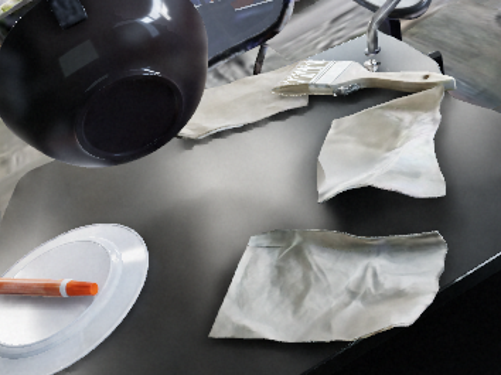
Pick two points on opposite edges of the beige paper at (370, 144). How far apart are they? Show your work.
Real size: about 10.6 cm
Opposite edges: (321, 147), (432, 141)
Apparent size = sqrt((432 - 321)^2 + (147 - 141)^2) = 111 px
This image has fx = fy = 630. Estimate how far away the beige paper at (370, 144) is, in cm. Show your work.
Depth = focal length * real size / apparent size = 630 * 10.6 / 111 = 60.2 cm
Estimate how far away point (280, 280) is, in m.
0.493
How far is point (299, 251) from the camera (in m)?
0.505
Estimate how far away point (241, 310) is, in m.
0.482
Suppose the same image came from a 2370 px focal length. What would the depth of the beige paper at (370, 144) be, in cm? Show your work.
Depth = focal length * real size / apparent size = 2370 * 10.6 / 111 = 226.3 cm
